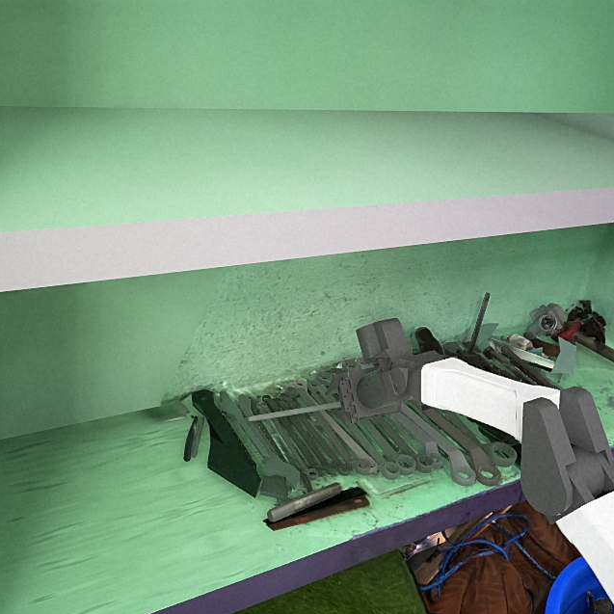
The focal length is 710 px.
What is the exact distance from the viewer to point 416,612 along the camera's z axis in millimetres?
1374

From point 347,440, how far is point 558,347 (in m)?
0.605

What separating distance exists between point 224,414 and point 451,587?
0.600 meters

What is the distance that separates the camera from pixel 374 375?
3.446 feet

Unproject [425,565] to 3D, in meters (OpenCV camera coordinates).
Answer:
(0.244, 0.533, 1.456)

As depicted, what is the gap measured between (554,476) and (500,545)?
2.425 feet

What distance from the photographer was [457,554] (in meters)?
1.456

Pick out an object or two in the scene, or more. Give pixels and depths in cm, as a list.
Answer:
- short steel pipe (334, 489): 103.9 cm
- long extension bar (279, 414): 116.2 cm
- ring spanner (508, 463): 113.3 cm

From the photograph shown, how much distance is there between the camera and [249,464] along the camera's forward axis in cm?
105.4

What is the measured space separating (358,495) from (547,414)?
1.228ft

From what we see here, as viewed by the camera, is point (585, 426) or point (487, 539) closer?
point (585, 426)

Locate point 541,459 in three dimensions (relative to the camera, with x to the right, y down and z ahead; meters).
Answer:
(0.256, 0.167, 0.773)

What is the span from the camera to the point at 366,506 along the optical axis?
1038 mm

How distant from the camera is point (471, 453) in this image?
1.144 meters

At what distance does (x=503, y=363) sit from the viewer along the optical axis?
143.9cm

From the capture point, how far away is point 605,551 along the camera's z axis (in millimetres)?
744

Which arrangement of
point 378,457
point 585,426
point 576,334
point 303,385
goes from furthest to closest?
point 576,334 → point 303,385 → point 378,457 → point 585,426
